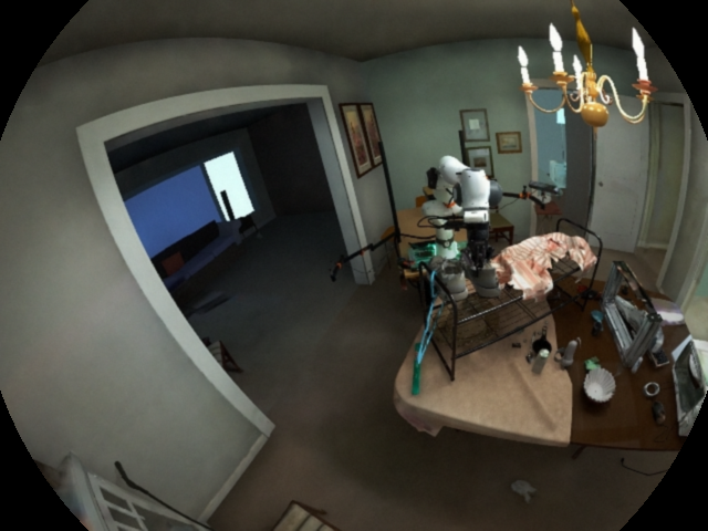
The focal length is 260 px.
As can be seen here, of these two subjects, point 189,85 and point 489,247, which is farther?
point 189,85

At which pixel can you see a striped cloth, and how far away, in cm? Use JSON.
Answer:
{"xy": [531, 276], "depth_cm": 78.6}

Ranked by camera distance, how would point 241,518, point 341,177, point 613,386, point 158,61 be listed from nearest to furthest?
point 613,386 → point 158,61 → point 241,518 → point 341,177

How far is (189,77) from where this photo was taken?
933 mm

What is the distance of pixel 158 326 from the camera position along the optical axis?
0.961m

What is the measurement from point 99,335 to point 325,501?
1497mm

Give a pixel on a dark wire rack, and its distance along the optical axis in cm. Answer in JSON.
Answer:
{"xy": [440, 283], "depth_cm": 78.0}

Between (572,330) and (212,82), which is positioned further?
(212,82)

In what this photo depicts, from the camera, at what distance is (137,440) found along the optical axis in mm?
745

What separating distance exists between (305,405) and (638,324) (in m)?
2.167

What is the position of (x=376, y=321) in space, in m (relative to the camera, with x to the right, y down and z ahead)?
(0.217, 0.534, 2.427)

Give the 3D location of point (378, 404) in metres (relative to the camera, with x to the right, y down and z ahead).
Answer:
(0.177, 0.989, 1.656)

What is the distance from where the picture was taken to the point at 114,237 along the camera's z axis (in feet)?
2.473

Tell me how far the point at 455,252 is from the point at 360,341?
117.2 centimetres

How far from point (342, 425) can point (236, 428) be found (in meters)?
0.726

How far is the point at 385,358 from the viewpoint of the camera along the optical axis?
79.10 inches

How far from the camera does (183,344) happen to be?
1.064m

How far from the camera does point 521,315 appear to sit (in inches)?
41.39

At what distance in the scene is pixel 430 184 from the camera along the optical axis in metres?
1.171
